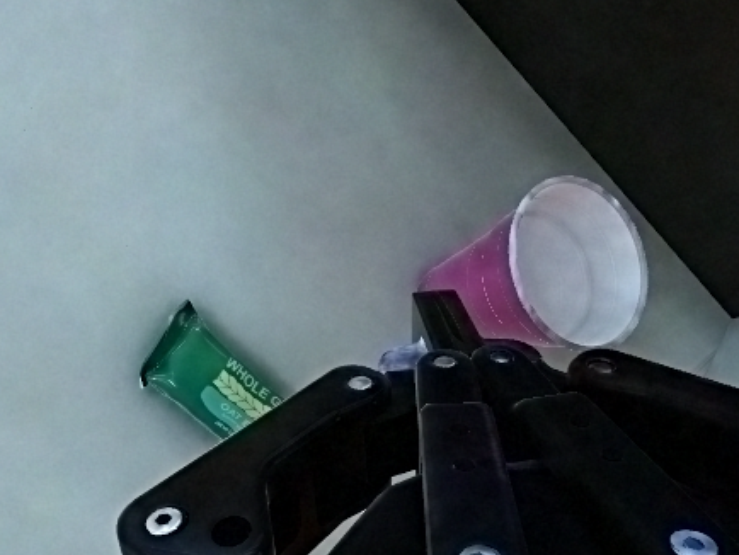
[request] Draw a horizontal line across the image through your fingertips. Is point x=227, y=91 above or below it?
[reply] In the image, point x=227, y=91 is above the fingertips.
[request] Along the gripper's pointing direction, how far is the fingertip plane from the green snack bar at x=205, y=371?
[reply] Around 13.5 cm to go.
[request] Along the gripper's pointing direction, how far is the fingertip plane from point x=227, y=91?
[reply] Around 25.9 cm to go.
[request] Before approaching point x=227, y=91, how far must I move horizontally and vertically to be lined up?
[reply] That's 8.3 cm to the left and 3.8 cm up.
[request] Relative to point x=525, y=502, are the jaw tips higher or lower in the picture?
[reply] In the picture, the jaw tips appear higher than point x=525, y=502.
